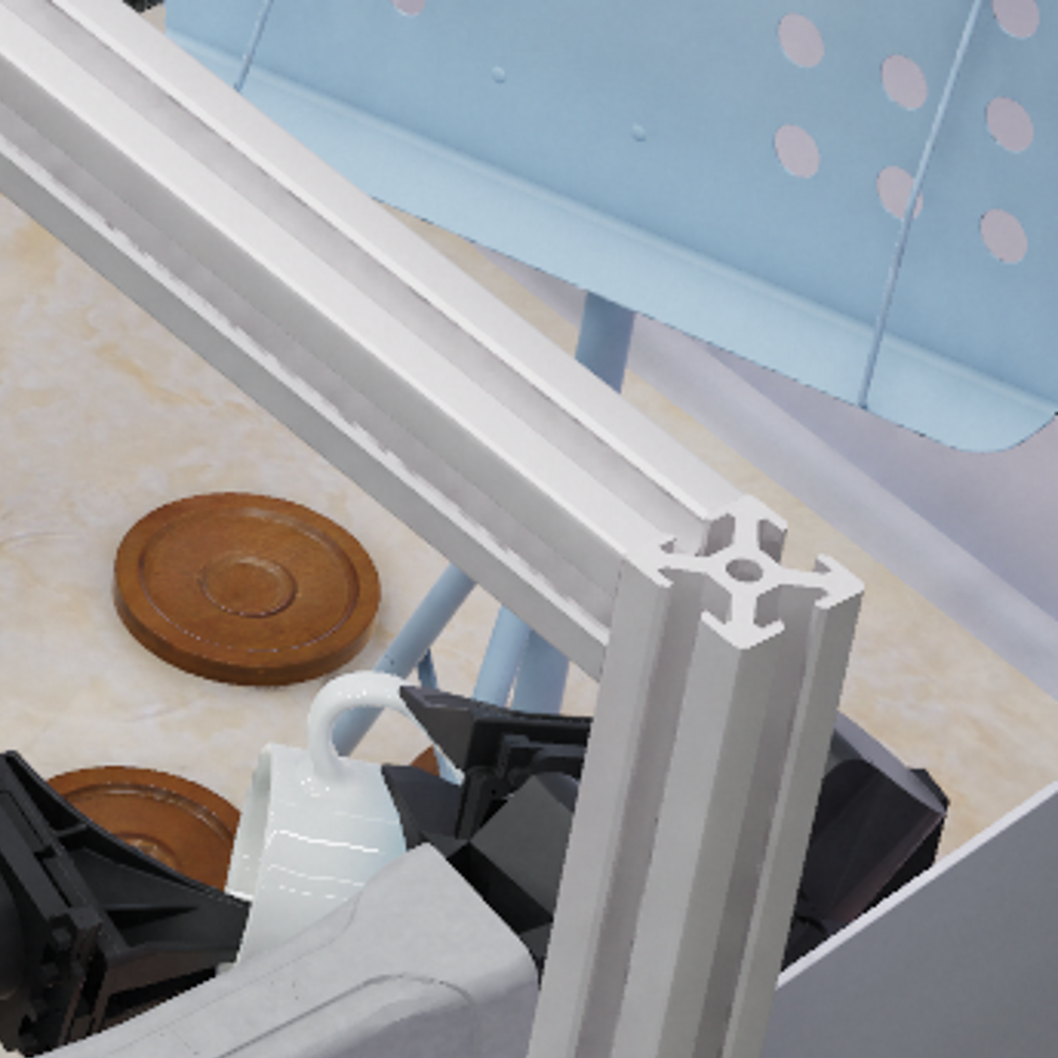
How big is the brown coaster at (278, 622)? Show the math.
Real size ≈ 11.2 cm
Edges: (110, 588), (380, 588)
Size in the image = 380 - 110 = 270 px
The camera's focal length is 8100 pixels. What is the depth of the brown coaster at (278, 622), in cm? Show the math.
Depth = focal length · real size / size in the image = 8100 · 11.2 / 270 = 336.0 cm
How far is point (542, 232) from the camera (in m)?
2.81
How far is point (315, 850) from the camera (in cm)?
281.9
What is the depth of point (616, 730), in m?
1.85
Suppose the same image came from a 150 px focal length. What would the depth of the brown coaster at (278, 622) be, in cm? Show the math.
Depth = focal length · real size / size in the image = 150 · 11.2 / 270 = 6.2 cm
